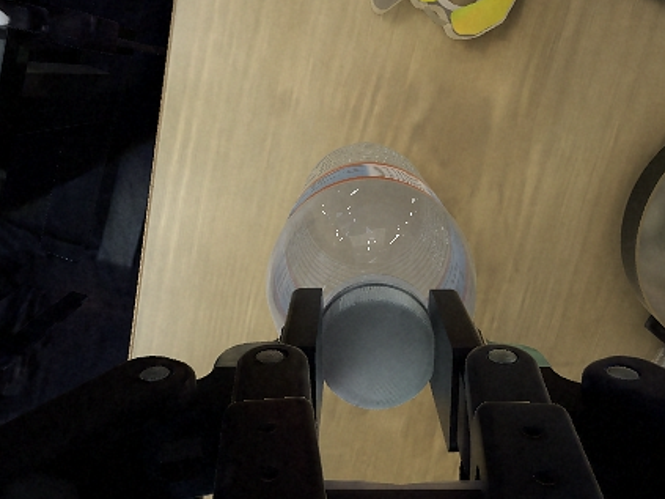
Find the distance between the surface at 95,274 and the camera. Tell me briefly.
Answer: The surface at 95,274 lies at roughly 48.8 inches from the camera.
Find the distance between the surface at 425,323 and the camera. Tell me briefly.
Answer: The surface at 425,323 lies at roughly 5.3 inches from the camera.
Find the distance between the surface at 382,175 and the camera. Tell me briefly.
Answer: The surface at 382,175 lies at roughly 7.6 inches from the camera.
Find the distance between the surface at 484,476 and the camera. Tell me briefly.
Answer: The surface at 484,476 lies at roughly 2.7 inches from the camera.
